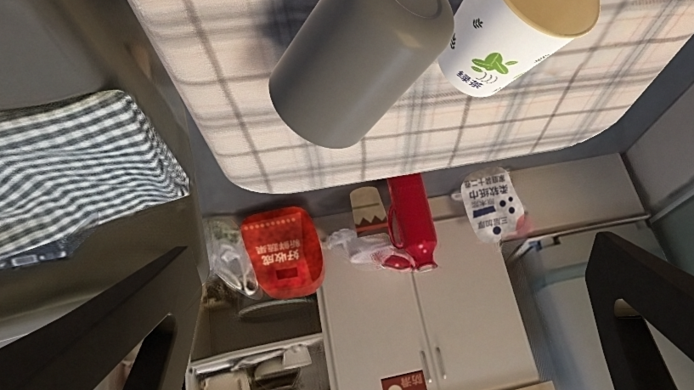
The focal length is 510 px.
### Should the TCP slide left or right to align with the grey cup at (358, 55)?
left

### How big is the sideways gap from the hand to the spot at pixel (448, 24), and which way? [mm] Number only. Use signs: + is right.
+33

